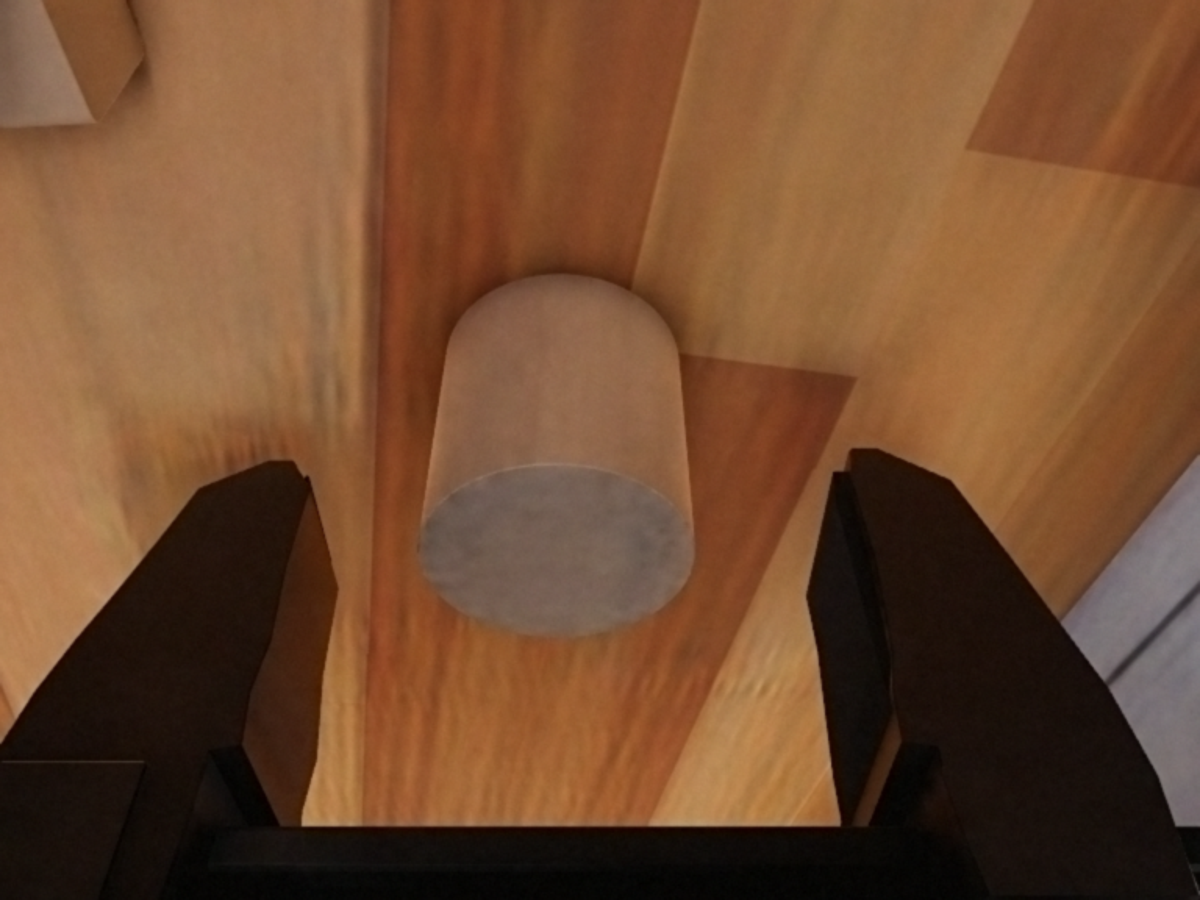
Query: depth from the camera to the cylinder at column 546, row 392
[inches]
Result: 4.2 in
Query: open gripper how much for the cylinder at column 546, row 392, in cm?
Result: 2.7 cm
